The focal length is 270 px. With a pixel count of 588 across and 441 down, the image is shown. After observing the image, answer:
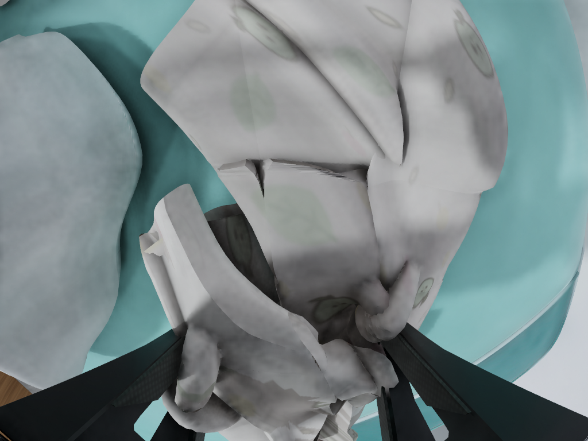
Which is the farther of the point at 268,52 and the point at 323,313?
the point at 323,313

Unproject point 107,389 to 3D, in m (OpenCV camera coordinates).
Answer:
(-0.038, 0.035, 0.038)

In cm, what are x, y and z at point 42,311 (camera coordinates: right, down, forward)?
(-9.9, 3.6, 6.9)

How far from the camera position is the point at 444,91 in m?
0.055

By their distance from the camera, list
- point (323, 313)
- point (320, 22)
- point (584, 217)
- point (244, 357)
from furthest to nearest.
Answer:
1. point (584, 217)
2. point (323, 313)
3. point (244, 357)
4. point (320, 22)

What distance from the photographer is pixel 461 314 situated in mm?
150

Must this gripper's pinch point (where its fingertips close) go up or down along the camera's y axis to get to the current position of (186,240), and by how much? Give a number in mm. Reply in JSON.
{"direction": "up", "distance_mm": 34}

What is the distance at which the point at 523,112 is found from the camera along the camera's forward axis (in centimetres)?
9.7

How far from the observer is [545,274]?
0.489ft

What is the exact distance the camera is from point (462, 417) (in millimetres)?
35

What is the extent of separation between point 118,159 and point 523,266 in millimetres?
237

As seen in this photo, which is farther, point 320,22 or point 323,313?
point 323,313

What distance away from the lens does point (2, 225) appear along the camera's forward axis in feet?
0.151

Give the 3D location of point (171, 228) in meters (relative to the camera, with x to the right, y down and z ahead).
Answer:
(-0.032, 0.002, 0.065)

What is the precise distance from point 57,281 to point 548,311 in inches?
15.23

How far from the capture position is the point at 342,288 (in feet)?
0.254

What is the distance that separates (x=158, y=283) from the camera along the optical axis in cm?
7.2

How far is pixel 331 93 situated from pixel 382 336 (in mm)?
65

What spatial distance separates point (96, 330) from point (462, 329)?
0.751 feet

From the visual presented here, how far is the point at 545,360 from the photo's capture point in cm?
31.4

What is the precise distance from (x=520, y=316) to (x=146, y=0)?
12.73 inches

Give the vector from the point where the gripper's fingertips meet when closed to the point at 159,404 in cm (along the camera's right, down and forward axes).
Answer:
(-11.4, 11.7, 7.6)

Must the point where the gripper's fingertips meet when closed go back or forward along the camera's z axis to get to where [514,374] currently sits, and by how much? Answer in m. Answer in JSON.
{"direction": "forward", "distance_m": 0.140}

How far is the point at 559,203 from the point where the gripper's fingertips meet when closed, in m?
0.196

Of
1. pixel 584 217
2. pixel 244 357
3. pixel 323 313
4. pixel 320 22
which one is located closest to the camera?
pixel 320 22

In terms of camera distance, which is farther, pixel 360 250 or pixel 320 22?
pixel 360 250

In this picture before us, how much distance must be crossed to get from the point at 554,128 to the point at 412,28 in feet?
0.451
